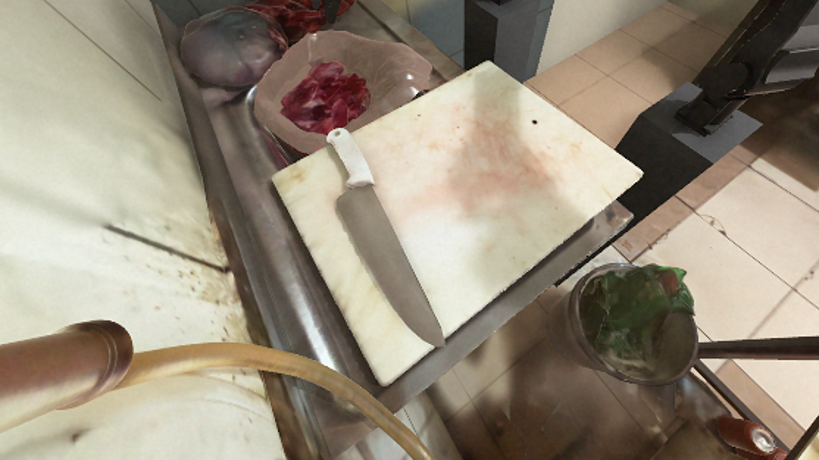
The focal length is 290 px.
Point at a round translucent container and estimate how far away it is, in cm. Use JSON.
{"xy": [603, 303], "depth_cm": 85.5}
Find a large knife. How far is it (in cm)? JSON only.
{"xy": [413, 313], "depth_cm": 36.8}
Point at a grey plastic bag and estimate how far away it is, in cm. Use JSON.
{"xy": [228, 41], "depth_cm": 60.5}
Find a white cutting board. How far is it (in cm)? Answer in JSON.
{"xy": [474, 150], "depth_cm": 49.6}
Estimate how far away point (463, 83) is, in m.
0.581
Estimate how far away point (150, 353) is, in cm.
17.2
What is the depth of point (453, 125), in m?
0.527
